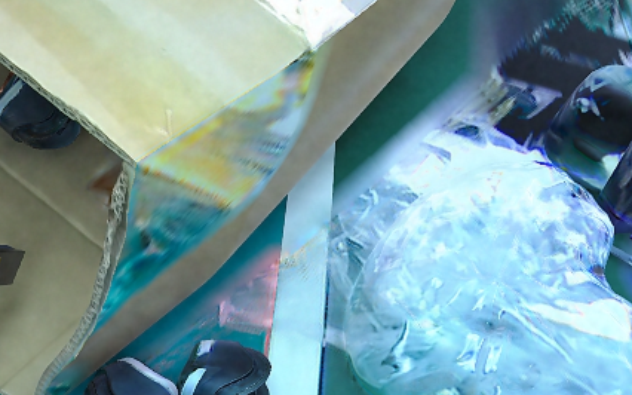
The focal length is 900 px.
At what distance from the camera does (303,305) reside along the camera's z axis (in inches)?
28.00

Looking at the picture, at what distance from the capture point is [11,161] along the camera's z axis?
27.63 inches

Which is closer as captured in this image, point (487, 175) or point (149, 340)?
point (149, 340)

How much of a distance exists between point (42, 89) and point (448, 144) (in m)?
0.576

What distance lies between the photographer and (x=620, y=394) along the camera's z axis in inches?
25.91

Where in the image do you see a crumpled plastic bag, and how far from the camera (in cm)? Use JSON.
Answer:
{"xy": [517, 327], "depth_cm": 66.3}

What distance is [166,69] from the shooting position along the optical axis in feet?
1.431

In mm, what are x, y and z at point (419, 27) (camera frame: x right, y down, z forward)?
(91, -150, 796)

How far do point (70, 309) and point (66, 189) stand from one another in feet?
0.360

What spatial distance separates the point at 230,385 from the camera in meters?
0.601

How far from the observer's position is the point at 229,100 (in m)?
0.443

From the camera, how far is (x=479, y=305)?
2.198 ft

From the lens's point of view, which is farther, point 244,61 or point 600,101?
point 600,101

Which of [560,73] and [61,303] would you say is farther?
[560,73]

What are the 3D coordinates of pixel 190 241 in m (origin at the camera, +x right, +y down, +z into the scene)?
(-0.071, 0.025, 0.517)

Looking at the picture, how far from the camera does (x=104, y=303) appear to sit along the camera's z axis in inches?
18.65

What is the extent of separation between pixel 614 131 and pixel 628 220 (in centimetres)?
10.2

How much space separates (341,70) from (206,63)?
135 mm
